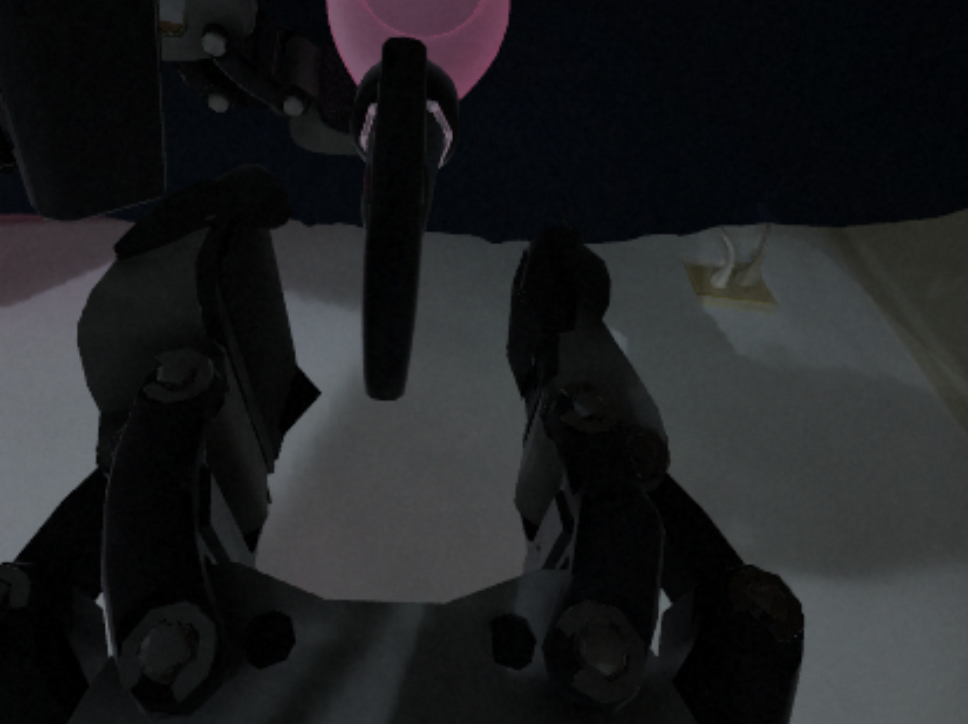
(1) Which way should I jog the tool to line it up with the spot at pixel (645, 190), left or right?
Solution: Right.
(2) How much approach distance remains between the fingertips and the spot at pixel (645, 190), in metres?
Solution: 0.194 metres.
